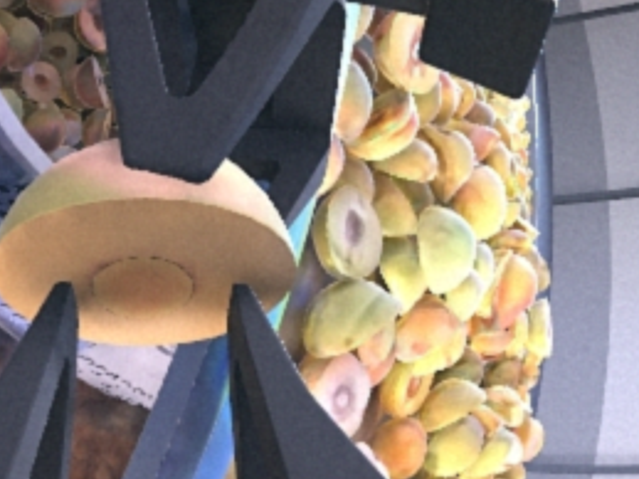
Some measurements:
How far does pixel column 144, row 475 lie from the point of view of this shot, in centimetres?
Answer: Roughly 22.6 cm.
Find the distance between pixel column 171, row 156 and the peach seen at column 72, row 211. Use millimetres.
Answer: Best guess: 19 mm.
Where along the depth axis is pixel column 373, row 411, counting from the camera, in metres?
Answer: About 0.494 m from the camera.
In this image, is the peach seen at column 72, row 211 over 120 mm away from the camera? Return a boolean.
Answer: False
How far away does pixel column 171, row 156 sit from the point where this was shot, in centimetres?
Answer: It's roughly 8.7 cm from the lens.
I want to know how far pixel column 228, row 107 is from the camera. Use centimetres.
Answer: 9.2 cm or so.
